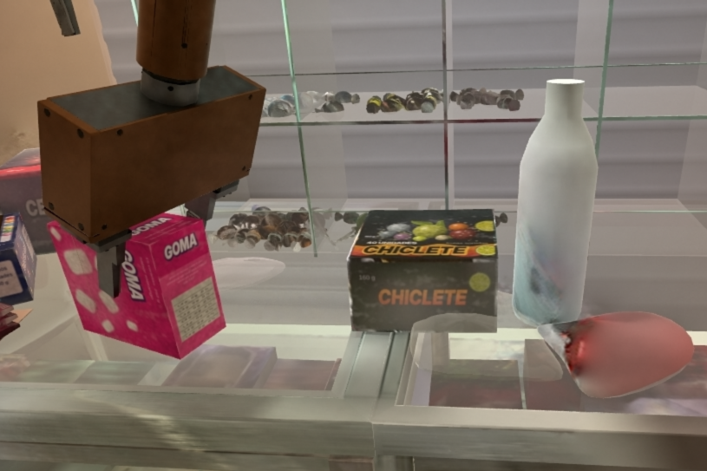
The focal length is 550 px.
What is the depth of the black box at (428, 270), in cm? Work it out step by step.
True size ≈ 12.5 cm
Endpoints: (347, 271), (497, 270)
Apparent size = √((497 - 347)² + (271 - 270)²) = 150 px
Depth = focal length × true size / apparent size = 550 × 12.5 / 150 = 45.8 cm
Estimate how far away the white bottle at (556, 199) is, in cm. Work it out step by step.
True size ≈ 19.8 cm
Endpoints: (549, 323), (564, 78)
Apparent size = √((564 - 549)² + (323 - 78)²) = 245 px
Depth = focal length × true size / apparent size = 550 × 19.8 / 245 = 44.4 cm
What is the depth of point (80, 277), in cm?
47.6
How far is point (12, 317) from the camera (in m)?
0.507
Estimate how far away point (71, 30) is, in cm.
45.7
